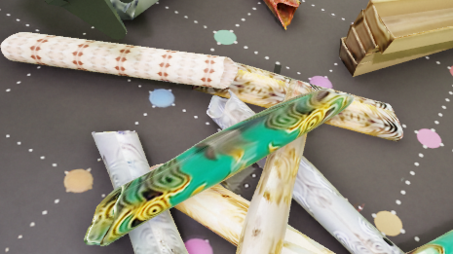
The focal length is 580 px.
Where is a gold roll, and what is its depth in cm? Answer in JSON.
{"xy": [275, 210], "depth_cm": 23.9}
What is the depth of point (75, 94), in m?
0.317
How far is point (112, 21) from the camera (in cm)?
25.2
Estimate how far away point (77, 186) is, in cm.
27.8
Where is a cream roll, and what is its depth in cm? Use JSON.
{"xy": [165, 61], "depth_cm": 30.8}
